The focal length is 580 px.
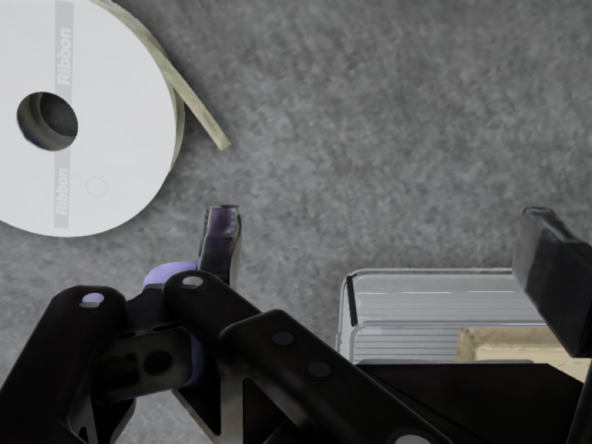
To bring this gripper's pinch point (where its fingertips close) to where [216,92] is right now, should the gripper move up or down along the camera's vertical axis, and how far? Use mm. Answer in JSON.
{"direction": "up", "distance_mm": 46}

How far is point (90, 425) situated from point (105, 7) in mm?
137

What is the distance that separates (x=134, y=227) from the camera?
0.727 ft

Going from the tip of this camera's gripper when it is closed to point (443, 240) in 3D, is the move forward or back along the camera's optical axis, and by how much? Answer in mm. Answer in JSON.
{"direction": "forward", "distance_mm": 56}

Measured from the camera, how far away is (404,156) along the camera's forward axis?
0.21m

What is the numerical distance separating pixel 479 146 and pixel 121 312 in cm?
15.1

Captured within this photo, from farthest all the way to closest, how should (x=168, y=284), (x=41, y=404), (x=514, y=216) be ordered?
(x=514, y=216), (x=168, y=284), (x=41, y=404)

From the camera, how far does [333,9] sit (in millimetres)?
189

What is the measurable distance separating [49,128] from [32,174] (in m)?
0.02

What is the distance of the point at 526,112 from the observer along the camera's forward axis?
0.681 feet

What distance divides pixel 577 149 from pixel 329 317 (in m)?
0.11

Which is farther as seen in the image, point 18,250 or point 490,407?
point 18,250

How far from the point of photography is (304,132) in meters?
0.21

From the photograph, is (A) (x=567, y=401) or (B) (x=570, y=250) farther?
(B) (x=570, y=250)

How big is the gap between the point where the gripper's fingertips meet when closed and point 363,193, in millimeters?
48

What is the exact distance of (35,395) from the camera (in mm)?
84

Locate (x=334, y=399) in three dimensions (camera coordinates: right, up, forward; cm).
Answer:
(0.5, -2.4, 7.9)

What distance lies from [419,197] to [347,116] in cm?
4.2

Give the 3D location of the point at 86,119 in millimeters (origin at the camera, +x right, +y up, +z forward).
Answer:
(-67, 33, 182)

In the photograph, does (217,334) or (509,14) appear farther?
(509,14)

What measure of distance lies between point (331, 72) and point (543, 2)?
70 millimetres

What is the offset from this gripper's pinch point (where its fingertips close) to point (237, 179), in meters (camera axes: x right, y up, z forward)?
(-0.045, 0.017, 0.044)

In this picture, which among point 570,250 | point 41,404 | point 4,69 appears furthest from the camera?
point 4,69

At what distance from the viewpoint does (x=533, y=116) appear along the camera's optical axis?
0.21 meters

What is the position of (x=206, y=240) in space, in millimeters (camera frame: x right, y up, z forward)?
(-21, -4, 136)

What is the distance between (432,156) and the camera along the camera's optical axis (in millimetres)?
212

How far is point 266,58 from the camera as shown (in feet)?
0.64
